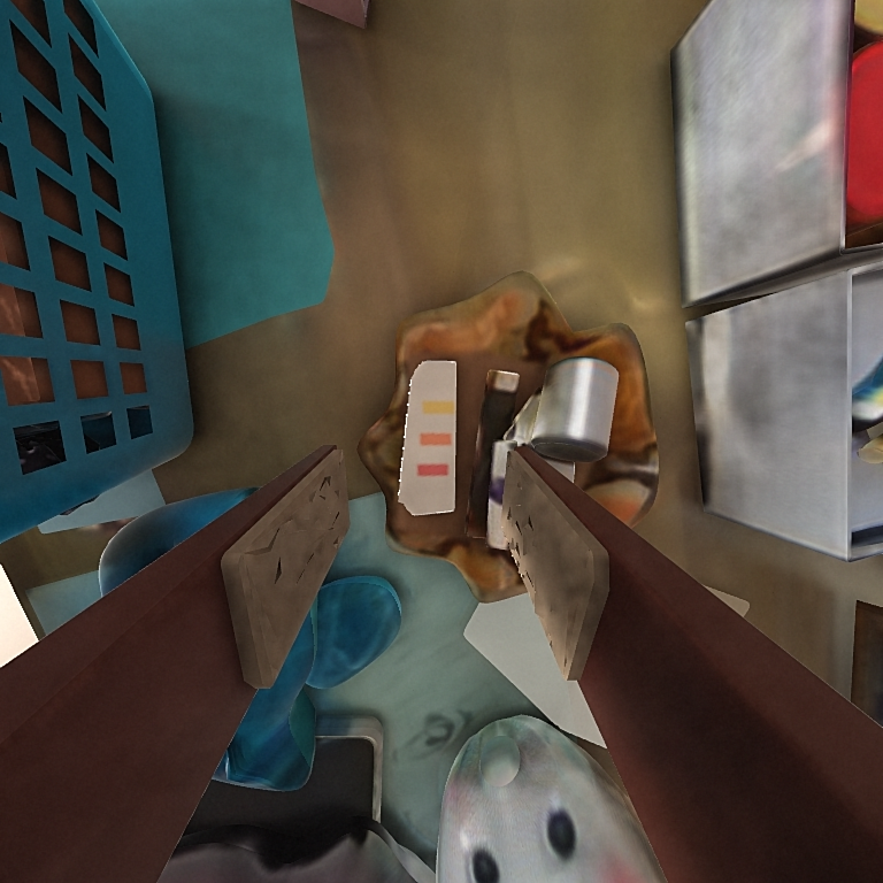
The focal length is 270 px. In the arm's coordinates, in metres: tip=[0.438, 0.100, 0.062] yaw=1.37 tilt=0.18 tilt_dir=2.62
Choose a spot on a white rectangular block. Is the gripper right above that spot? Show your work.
White rectangular block: at (437, 444)
Spot straight below the gripper: (421, 450)
Offset right in the image ≈ 0.008 m
Offset up in the image ≈ 0.003 m
Image right, in the arm's axes = (cos(yaw), sin(yaw)) = (cos(1.37), sin(1.37)) = (0.199, 0.980)
Image up, in the arm's axes = (-sin(yaw), cos(yaw)) = (-0.980, 0.199)
Move = offset right · image right + offset up · image up = 0.008 · (0.199, 0.980) + 0.003 · (-0.980, 0.199) = (-0.001, 0.008) m
Target = tip + move = (0.438, 0.100) + (-0.001, 0.008) = (0.437, 0.108) m
Distance to move = √((-0.001)² + 0.008²) = 0.008 m
Lined up (within 0.02 m)? 0.008 < 0.02, so yes
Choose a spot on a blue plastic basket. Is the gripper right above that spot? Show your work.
Blue plastic basket: at (129, 113)
Spot straight below the gripper: (421, 450)
Offset right in the image ≈ -0.115 m
Offset up in the image ≈ 0.136 m
Image right, in the arm's axes = (cos(yaw), sin(yaw)) = (cos(1.37), sin(1.37)) = (0.199, 0.980)
Image up, in the arm's axes = (-sin(yaw), cos(yaw)) = (-0.980, 0.199)
Move = offset right · image right + offset up · image up = -0.115 · (0.199, 0.980) + 0.136 · (-0.980, 0.199) = (-0.156, -0.086) m
Target = tip + move = (0.438, 0.100) + (-0.156, -0.086) = (0.282, 0.014) m
Distance to move = √((-0.156)² + (-0.086)²) = 0.178 m
Lined up (within 0.02 m)? 0.178 ≥ 0.02, so no
